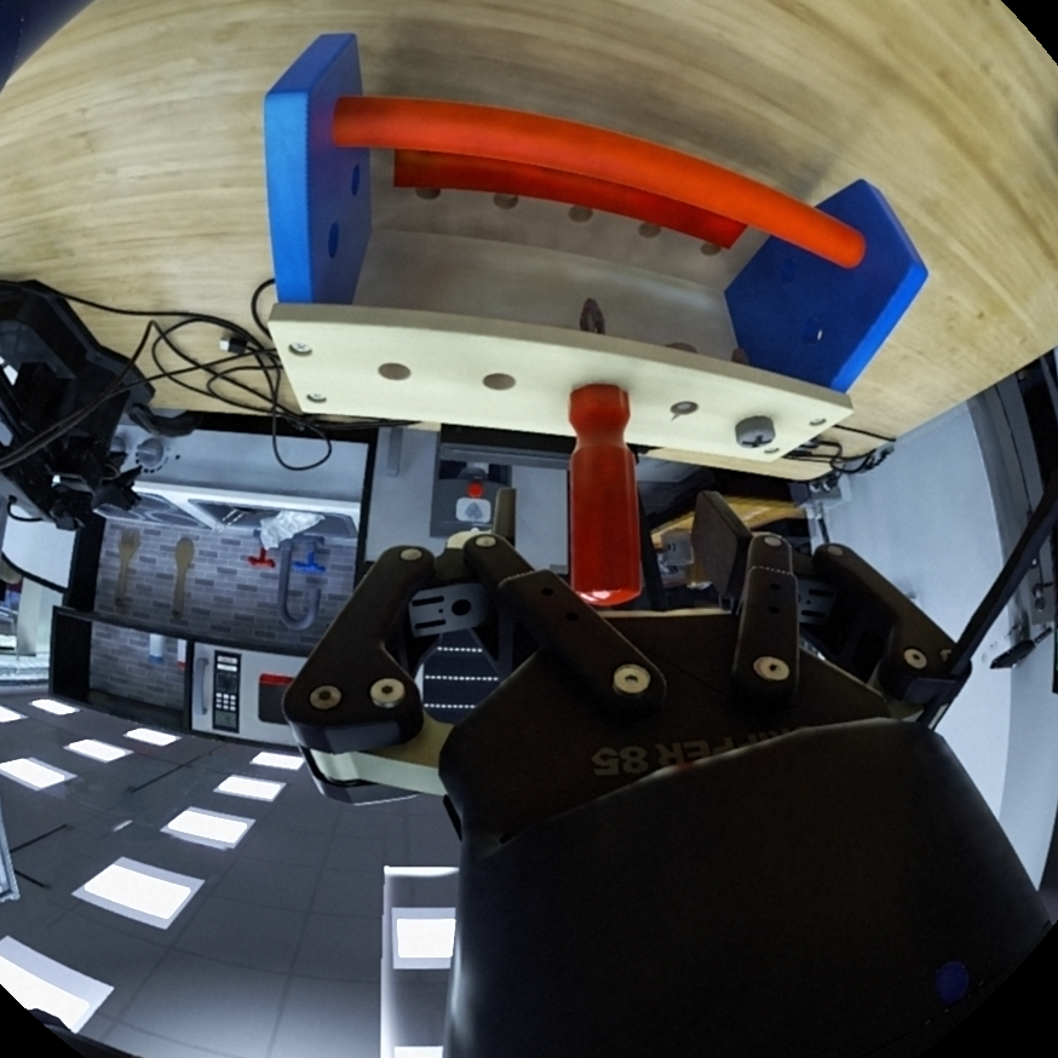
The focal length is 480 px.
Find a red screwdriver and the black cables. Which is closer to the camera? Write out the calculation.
Red screwdriver: at (607, 404), depth ≈ 17.5 cm
Black cables: at (177, 352), depth ≈ 34.3 cm
Compare the depths: 17.5 < 34.3
Answer: red screwdriver
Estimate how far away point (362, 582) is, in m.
0.103
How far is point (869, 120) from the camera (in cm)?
13.6
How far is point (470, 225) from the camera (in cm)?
23.5
